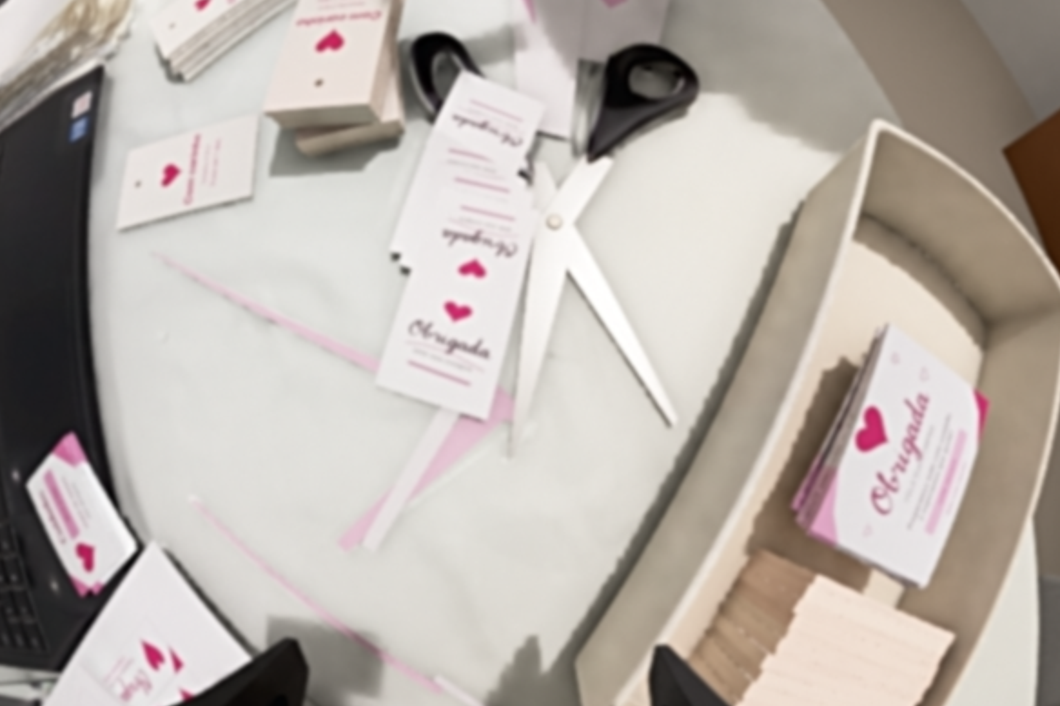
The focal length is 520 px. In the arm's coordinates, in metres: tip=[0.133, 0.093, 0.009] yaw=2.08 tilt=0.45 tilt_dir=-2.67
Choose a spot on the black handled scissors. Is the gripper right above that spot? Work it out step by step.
Black handled scissors: pixel (610, 102)
Spot straight below the gripper: (489, 569)
Offset right in the picture: about 0.052 m
Offset up in the picture: about 0.198 m
Picture right, in the arm's axes = (cos(yaw), sin(yaw)) = (cos(2.08), sin(2.08)) = (-0.487, 0.873)
Picture up, in the arm's axes = (-sin(yaw), cos(yaw)) = (-0.873, -0.487)
Move = offset right * picture right + offset up * picture up = 0.052 * (-0.487, 0.873) + 0.198 * (-0.873, -0.487) = (-0.198, -0.051) m
Target = tip + move = (0.133, 0.093) + (-0.198, -0.051) = (-0.065, 0.042) m
Distance to move = sqrt((-0.198)^2 + (-0.051)^2) = 0.204 m
Lined up (within 0.02 m)? 0.204 >= 0.02, so no
